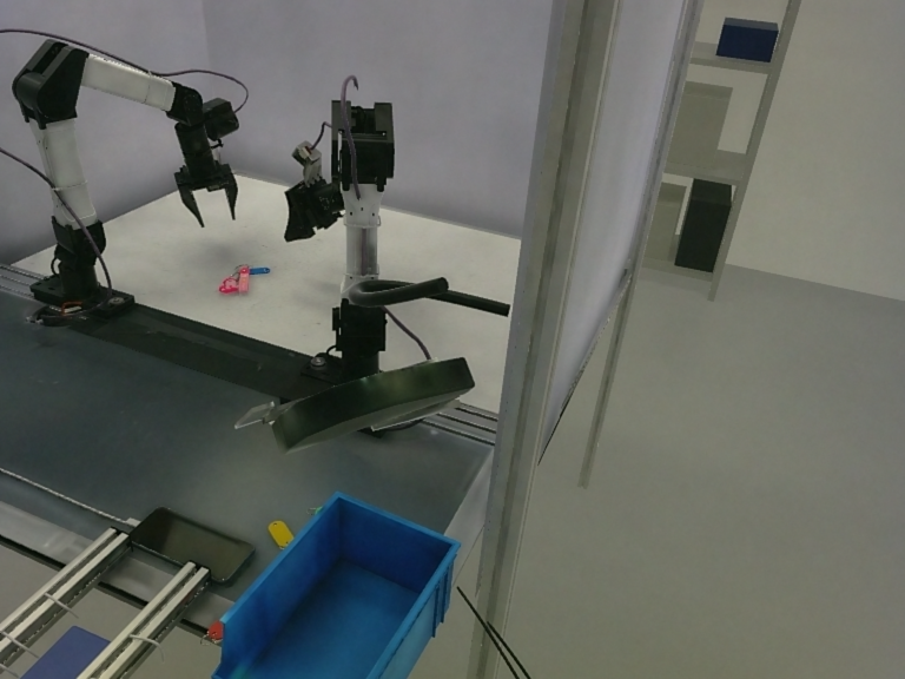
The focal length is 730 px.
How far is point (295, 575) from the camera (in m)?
0.824
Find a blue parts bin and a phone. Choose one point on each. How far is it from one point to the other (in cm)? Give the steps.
Blue parts bin: pixel (347, 556), depth: about 91.8 cm
Phone: pixel (228, 549), depth: about 91.7 cm
Gap across the image: about 14.9 cm
Depth gap = 91.8 - 91.7 = 0.1 cm
Total distance = sqrt(gap across the image^2 + depth gap^2) = sqrt(14.9^2 + 0.1^2) = 14.9 cm
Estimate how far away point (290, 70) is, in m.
1.918
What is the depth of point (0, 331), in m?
1.314
